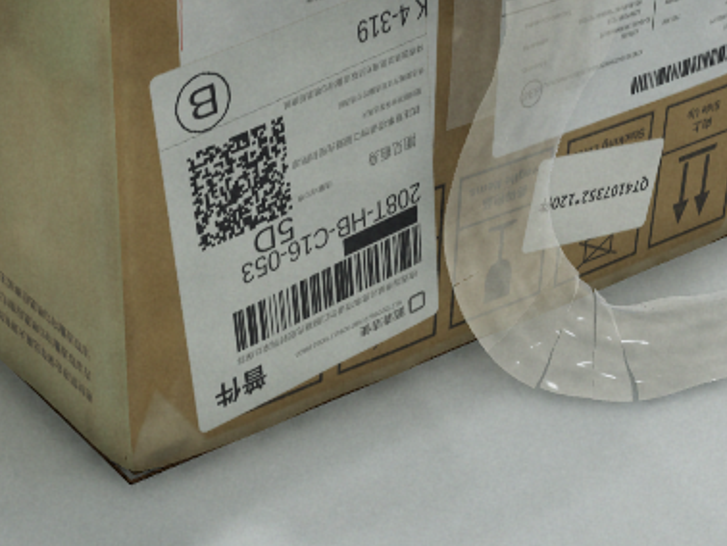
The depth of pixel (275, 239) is 45.1 centimeters.
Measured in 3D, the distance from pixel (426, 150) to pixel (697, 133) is 10.8 centimeters.
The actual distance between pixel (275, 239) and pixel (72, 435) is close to 7.8 centimeters.
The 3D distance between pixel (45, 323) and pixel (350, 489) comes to 9.0 centimeters.
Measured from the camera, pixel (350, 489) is 46.0 centimeters away.
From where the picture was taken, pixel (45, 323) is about 47.2 centimeters away.
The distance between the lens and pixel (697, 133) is 53.9 centimeters.
